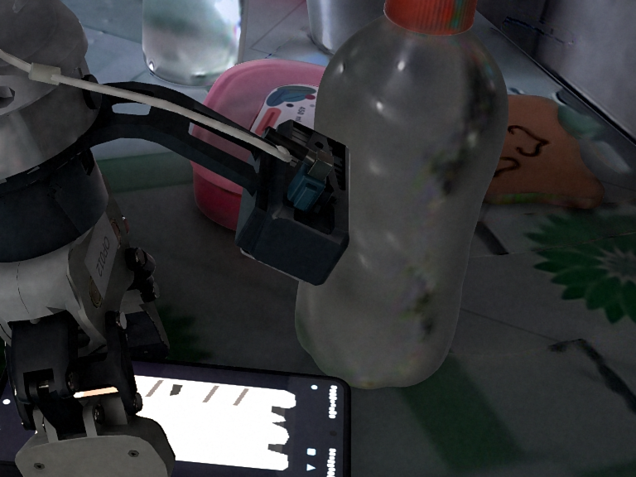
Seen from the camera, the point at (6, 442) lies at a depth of 46.2 centimetres.
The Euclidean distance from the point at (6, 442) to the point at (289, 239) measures 16.3 centimetres.
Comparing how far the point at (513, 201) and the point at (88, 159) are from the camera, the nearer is the point at (88, 159).
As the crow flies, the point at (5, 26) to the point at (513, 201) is 41.5 centimetres.
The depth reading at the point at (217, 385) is 50.5 centimetres.
